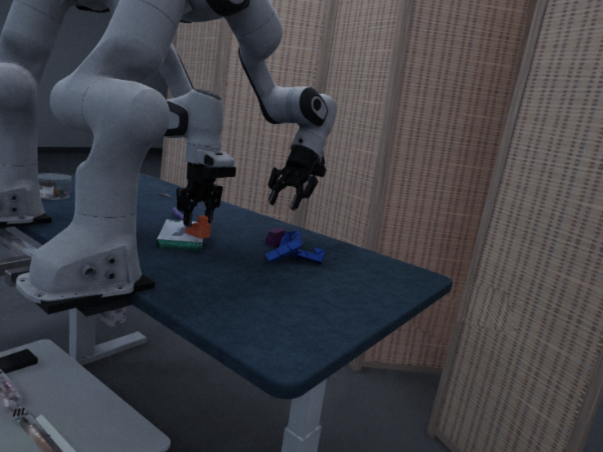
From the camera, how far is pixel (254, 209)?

about 7.7 feet

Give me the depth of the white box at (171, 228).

about 4.1 feet

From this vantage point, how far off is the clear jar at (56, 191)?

about 4.7 feet

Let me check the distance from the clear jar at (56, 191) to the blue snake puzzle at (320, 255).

about 2.9 feet

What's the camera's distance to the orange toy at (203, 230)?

about 3.9 feet

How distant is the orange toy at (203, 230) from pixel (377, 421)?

about 3.6 feet

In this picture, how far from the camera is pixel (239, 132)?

about 7.3 feet

